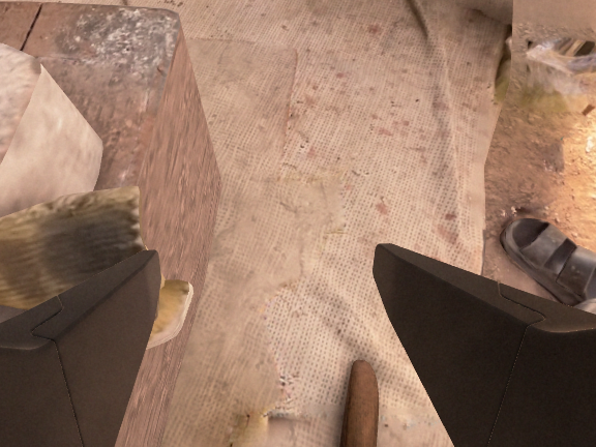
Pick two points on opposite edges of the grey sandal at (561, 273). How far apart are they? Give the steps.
Physical size: about 12.8 cm
Opposite edges: (549, 294), (579, 245)
Size in the image = sqrt((579 - 549)^2 + (294 - 245)^2) = 57 px
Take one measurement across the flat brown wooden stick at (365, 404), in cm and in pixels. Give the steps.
Physical size: about 3.5 cm
Opposite edges: (345, 402), (378, 406)
Size in the image = sqrt((378 - 345)^2 + (406 - 402)^2) = 33 px
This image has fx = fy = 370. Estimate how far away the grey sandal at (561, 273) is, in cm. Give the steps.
Distance = focal length * physical size / size in the image = 370 * 12.8 / 57 = 83.1 cm
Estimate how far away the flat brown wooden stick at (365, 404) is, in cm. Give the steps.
Distance = focal length * physical size / size in the image = 370 * 3.5 / 33 = 39.2 cm
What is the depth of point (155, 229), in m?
0.268
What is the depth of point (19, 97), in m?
0.163
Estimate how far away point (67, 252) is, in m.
0.153
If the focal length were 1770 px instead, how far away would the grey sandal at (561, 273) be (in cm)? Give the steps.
Distance = focal length * physical size / size in the image = 1770 * 12.8 / 57 = 397.5 cm
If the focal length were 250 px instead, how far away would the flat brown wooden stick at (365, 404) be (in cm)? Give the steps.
Distance = focal length * physical size / size in the image = 250 * 3.5 / 33 = 26.5 cm
